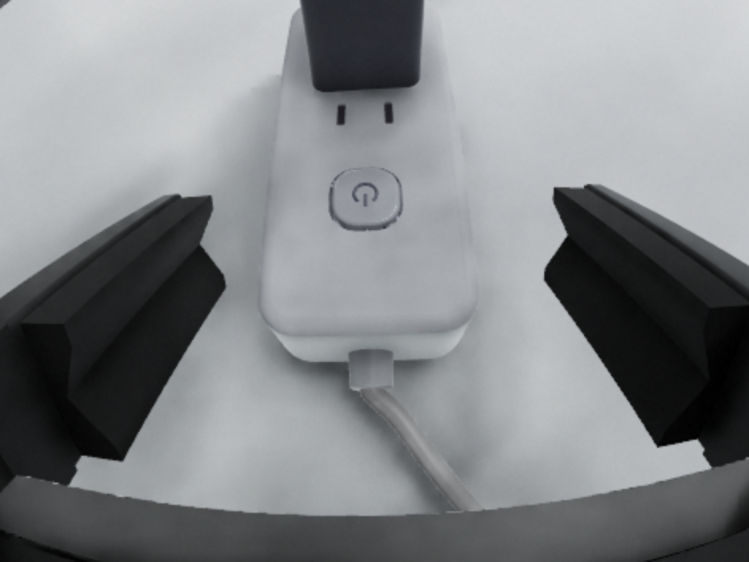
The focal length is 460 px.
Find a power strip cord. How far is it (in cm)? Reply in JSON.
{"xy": [460, 494], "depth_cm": 10.2}
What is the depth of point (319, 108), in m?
0.118
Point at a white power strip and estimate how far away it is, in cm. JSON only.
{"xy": [329, 251], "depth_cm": 10.3}
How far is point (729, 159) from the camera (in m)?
0.153
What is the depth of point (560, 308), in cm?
13.1
